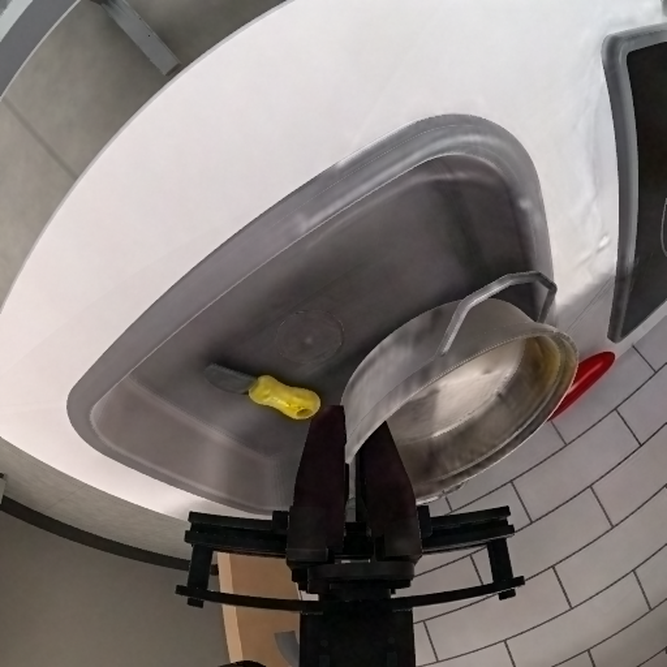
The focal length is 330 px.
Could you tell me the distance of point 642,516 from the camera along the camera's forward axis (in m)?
0.132

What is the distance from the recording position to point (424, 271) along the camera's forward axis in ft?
0.538

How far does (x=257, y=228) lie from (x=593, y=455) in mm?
257

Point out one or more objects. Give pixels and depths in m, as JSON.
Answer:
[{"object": "silver metal pot", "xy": [487, 387], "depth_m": 0.143}, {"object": "yellow handled knife", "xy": [253, 386], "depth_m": 0.181}]

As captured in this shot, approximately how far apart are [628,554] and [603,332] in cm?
15.6

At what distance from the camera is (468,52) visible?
0.209ft

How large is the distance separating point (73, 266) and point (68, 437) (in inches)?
4.12

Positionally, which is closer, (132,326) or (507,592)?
(507,592)

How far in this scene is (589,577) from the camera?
0.132 meters

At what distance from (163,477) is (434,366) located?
161mm

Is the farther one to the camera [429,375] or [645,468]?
[645,468]

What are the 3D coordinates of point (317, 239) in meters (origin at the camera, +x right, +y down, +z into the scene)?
(-0.007, -0.041, 0.141)

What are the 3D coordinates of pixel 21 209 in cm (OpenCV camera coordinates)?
(-62.9, -25.1, 42.9)

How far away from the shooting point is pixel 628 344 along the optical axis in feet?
0.638

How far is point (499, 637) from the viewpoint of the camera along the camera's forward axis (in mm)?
139

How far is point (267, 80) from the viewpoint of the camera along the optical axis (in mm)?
63

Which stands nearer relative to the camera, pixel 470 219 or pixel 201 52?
pixel 470 219

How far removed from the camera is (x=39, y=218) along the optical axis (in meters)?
0.457
